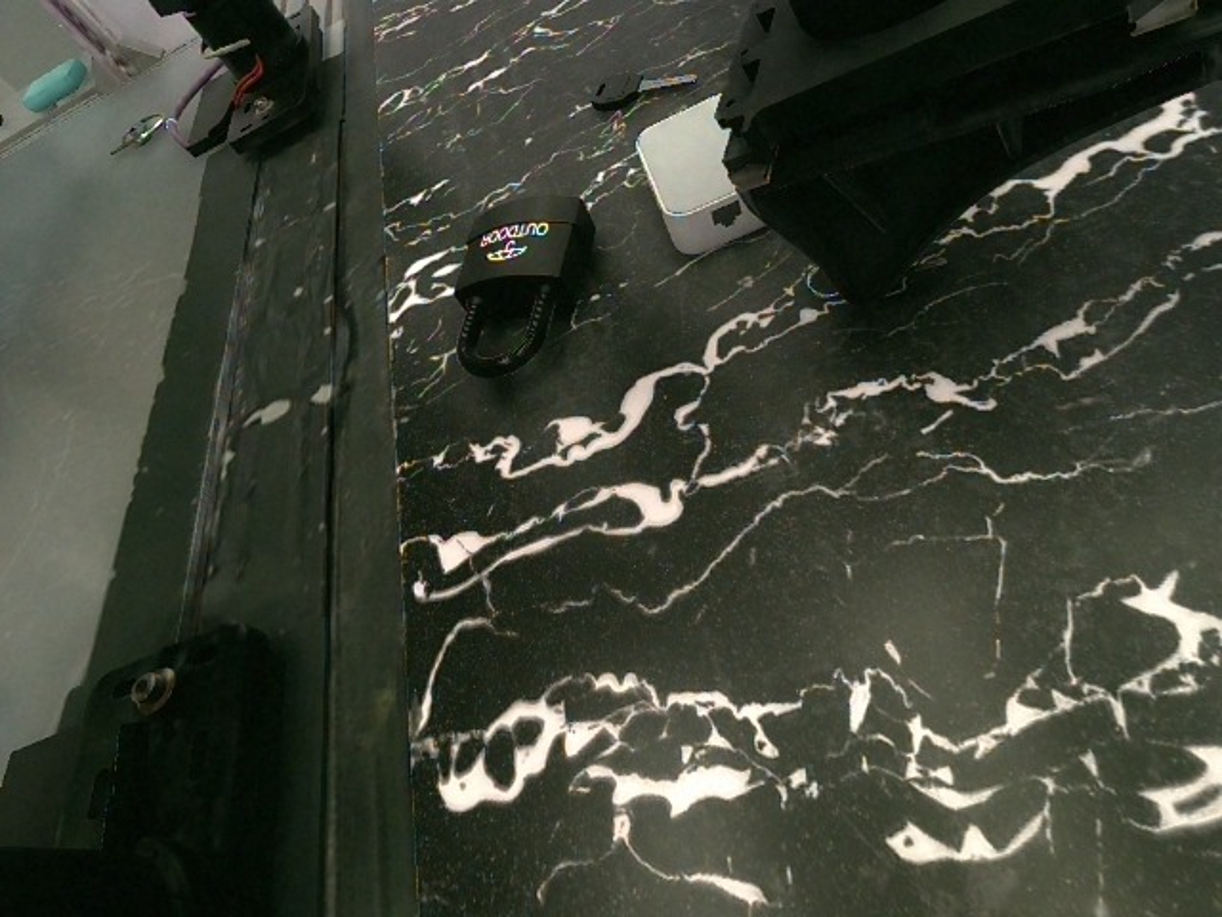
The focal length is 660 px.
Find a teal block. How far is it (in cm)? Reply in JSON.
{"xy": [58, 88], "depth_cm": 81.0}
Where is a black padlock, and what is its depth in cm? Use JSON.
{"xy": [505, 262], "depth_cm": 28.0}
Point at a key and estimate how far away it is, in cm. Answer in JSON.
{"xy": [625, 90], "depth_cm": 35.9}
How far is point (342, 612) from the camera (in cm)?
25.8
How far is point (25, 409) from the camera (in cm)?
42.9
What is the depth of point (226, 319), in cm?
39.7
